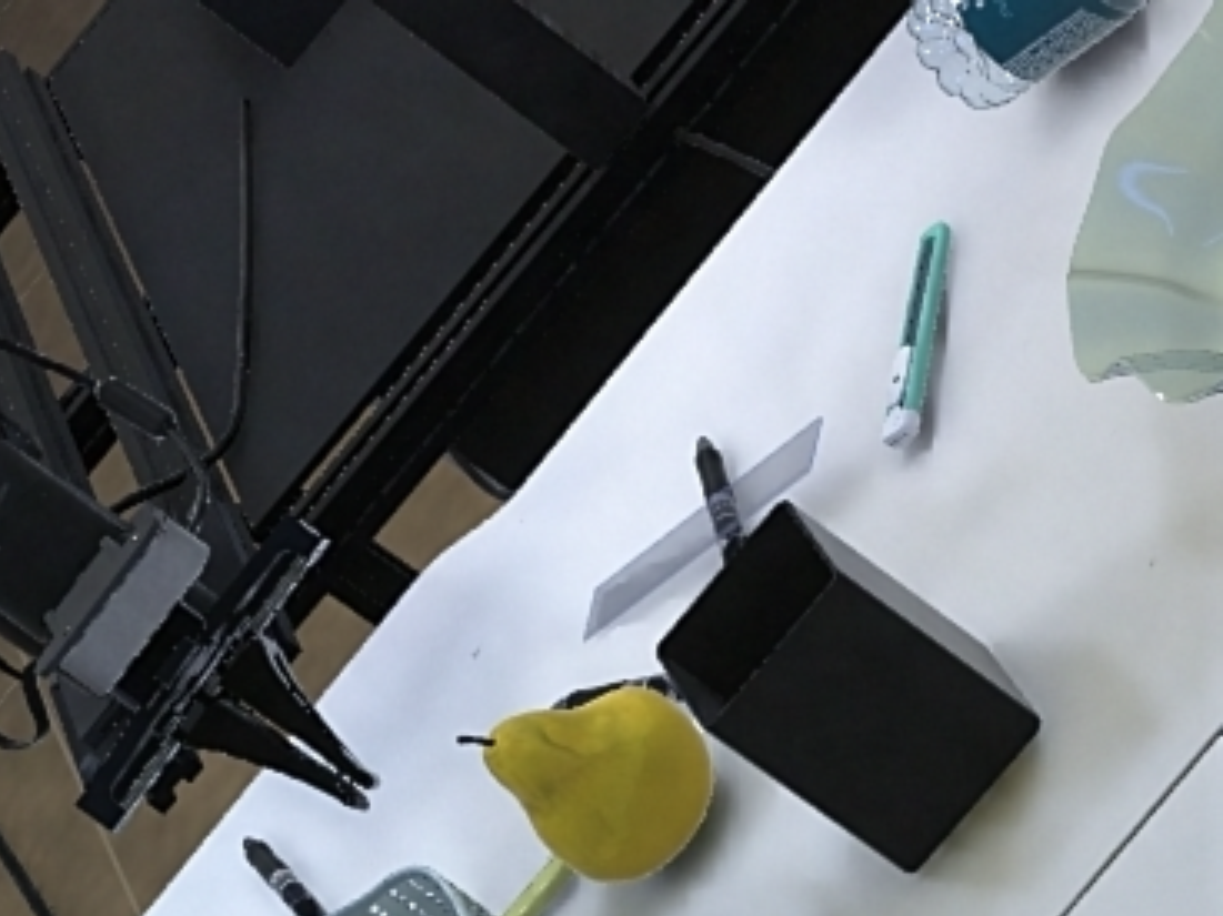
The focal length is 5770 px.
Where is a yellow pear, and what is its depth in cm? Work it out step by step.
Pixel: (618, 747)
Edge pixels: (532, 825), (676, 705)
Size in pixels = sqrt((676 - 532)**2 + (825 - 705)**2) = 187 px
Physical size ~ 7.2 cm
Depth = focal length * physical size / size in pixels = 5770 * 7.2 / 187 = 222.2 cm
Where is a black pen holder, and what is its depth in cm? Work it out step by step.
Pixel: (794, 597)
Edge pixels: (707, 586), (986, 792)
Size in pixels = sqrt((986 - 707)**2 + (792 - 586)**2) = 347 px
Physical size ~ 12.6 cm
Depth = focal length * physical size / size in pixels = 5770 * 12.6 / 347 = 209.5 cm
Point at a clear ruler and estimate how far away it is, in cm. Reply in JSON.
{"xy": [738, 501], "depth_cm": 230.7}
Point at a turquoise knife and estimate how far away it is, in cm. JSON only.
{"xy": [894, 434], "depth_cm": 224.0}
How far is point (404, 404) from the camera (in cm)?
269.8
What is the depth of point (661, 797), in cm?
219.5
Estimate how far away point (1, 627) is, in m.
2.636
